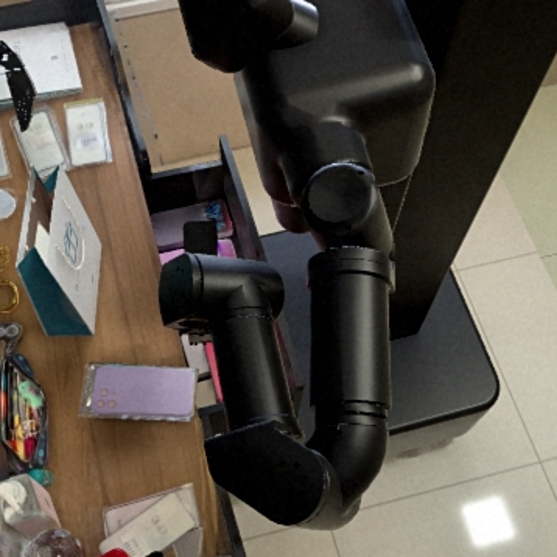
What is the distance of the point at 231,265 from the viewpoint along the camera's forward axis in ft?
2.714

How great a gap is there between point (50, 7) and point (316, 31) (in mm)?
891

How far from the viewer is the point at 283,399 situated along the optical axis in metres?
0.771

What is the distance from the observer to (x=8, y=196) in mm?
1364

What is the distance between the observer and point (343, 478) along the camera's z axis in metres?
0.696

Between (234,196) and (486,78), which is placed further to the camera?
(234,196)

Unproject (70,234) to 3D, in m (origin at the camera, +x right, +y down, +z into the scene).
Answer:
(-0.331, -0.070, 1.147)

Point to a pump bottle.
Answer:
(22, 507)

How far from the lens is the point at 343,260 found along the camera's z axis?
2.508 ft

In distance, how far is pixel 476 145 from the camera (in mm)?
1070

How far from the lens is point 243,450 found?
0.699 meters

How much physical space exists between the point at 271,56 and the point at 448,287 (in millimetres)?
1049

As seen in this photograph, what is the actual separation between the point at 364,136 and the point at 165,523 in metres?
0.649

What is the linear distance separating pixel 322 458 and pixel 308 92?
1.331 feet

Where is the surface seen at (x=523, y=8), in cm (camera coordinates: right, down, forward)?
(27.7, -30.5, 84.9)

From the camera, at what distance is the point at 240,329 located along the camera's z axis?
0.796 m

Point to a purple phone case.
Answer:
(100, 399)
